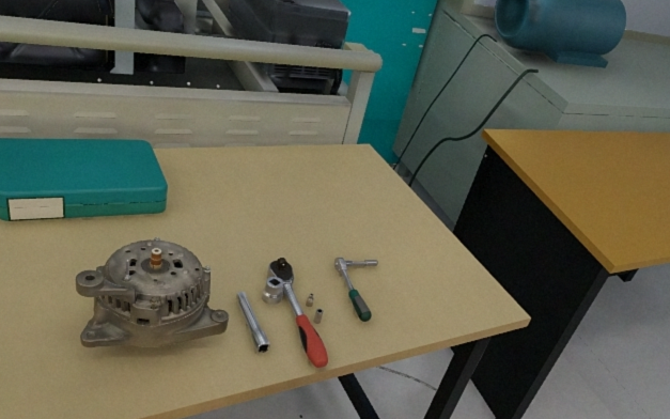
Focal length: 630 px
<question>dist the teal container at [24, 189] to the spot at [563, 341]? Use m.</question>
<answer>1.26 m</answer>
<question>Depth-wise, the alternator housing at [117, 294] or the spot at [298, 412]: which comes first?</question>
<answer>the alternator housing at [117, 294]</answer>
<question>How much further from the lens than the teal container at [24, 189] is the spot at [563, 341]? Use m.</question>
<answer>0.52 m</answer>
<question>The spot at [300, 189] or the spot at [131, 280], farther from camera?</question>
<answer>the spot at [300, 189]</answer>
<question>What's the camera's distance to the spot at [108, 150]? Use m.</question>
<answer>1.24 m</answer>
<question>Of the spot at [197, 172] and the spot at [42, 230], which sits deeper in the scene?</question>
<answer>the spot at [197, 172]</answer>
